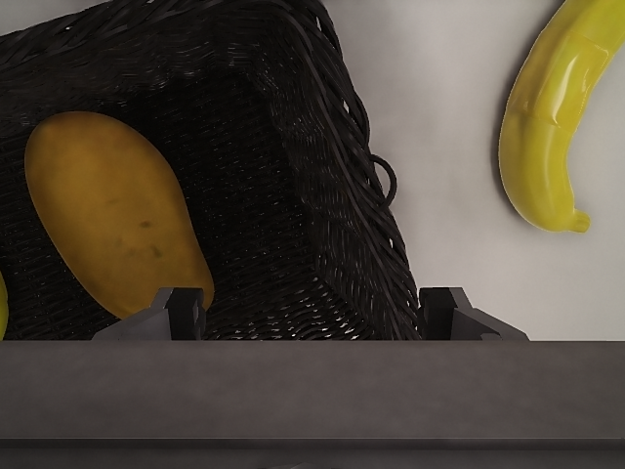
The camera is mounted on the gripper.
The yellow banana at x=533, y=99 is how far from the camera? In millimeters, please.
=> 285 mm
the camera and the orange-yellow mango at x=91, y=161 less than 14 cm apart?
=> no
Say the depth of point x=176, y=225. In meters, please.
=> 0.265 m
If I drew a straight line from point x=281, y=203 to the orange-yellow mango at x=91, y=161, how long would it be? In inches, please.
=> 4.0 in
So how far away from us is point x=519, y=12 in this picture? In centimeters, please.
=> 30.0 cm
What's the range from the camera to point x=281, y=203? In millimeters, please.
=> 305 mm
